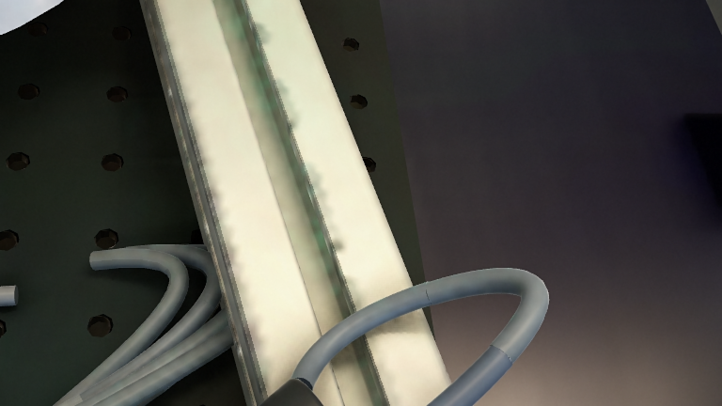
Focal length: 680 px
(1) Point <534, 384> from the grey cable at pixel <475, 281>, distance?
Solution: approx. 8.6 centimeters
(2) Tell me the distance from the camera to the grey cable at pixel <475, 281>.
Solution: approx. 13.4 centimeters
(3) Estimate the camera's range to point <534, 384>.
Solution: approx. 20.5 centimeters
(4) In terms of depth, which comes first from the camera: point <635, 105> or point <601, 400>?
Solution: point <601, 400>
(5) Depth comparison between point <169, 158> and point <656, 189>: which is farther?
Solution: point <656, 189>
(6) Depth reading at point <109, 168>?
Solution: approx. 20.3 centimeters
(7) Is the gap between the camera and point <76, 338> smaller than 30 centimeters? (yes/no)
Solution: yes
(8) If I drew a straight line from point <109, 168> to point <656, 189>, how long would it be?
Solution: approx. 18.9 centimeters
